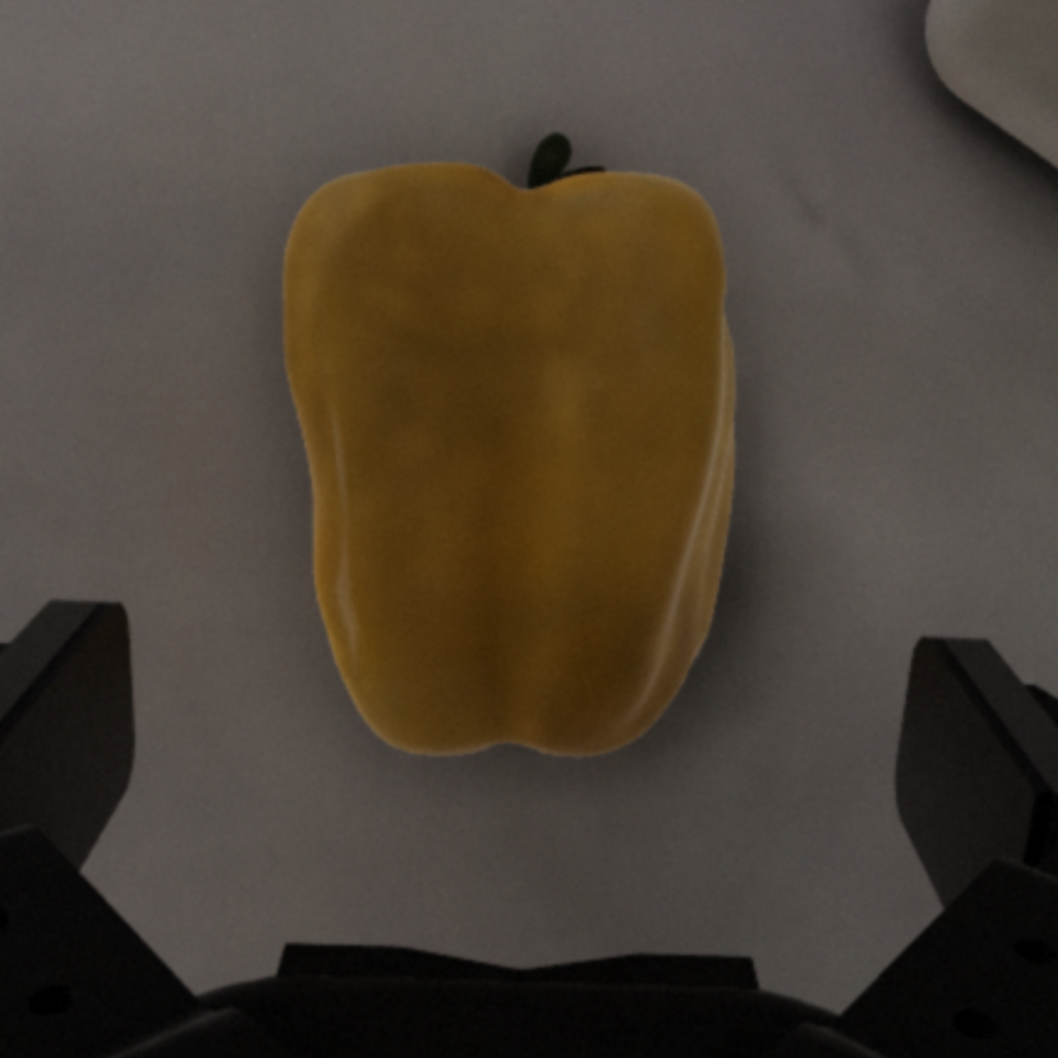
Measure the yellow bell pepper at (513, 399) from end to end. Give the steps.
Real size ≈ 8.2 cm
Opposite edges: (492, 171), (546, 753)
Size in pixels = √((546 − 492)² + (753 − 171)²) = 584 px
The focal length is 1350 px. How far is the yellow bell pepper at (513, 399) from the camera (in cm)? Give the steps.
Distance = focal length × real size ÷ size in pixels = 1350 × 8.2 ÷ 584 = 19.0 cm
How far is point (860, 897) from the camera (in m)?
0.25
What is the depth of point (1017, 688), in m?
0.13
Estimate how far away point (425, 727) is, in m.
0.20
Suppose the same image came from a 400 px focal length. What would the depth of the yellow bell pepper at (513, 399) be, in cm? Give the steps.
Distance = focal length × real size ÷ size in pixels = 400 × 8.2 ÷ 584 = 5.6 cm
